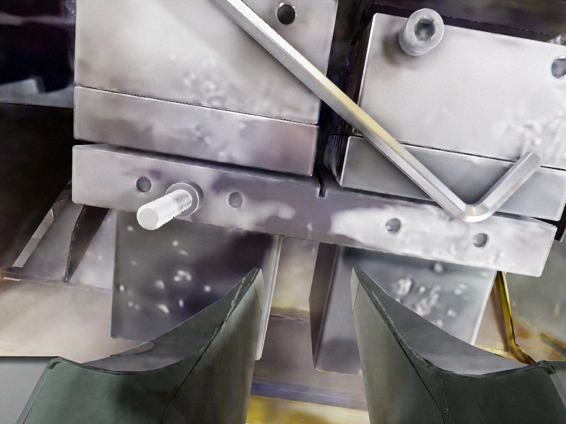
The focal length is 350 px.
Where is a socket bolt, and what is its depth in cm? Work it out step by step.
Position in the image: (426, 25)
Endpoints: (407, 18), (435, 46)
Size in the image = sqrt((435 - 407)^2 + (46 - 18)^2) = 40 px
Actual size ≈ 1.6 cm
Depth = focal length * actual size / size in the image = 350 * 1.6 / 40 = 14.0 cm
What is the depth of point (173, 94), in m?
0.162
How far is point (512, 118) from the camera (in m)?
0.164
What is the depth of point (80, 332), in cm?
39.9
